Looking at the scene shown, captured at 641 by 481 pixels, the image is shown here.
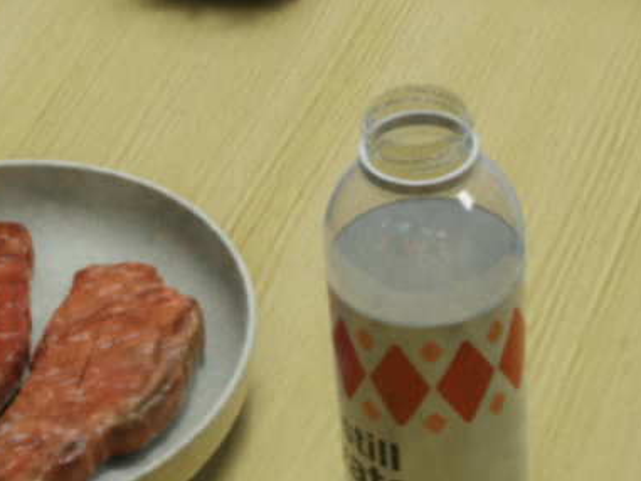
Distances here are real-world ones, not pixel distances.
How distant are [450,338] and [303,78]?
0.343 meters

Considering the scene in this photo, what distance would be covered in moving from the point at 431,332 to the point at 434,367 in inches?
0.61

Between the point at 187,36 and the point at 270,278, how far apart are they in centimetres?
17.4

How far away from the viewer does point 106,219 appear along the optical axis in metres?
1.122

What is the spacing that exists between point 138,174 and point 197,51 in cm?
8.9

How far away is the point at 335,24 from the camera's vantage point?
4.070ft

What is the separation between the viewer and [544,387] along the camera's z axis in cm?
105.1

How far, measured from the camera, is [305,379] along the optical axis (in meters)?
1.064

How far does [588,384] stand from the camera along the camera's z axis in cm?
105.1

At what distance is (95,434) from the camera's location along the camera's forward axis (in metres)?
1.017

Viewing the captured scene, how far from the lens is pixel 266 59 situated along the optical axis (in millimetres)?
1224

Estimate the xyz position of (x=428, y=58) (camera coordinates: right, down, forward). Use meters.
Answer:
(0.048, -0.081, 1.216)

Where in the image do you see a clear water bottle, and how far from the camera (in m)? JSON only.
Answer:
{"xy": [397, 253], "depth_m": 0.871}

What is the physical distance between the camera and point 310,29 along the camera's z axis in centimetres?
123.9

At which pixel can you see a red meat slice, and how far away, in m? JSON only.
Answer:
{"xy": [66, 416], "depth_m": 1.027}

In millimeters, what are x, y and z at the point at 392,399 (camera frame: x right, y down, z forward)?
(24, 52, 909)
